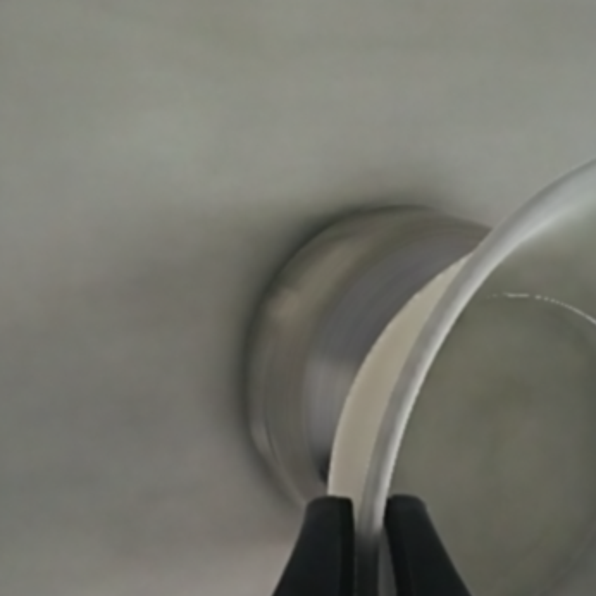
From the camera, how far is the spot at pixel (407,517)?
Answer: 11.8 cm.
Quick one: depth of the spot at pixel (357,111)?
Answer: 34.0 cm.
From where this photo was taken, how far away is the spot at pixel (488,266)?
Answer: 12.1 cm.
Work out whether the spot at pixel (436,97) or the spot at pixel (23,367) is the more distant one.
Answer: The spot at pixel (436,97).
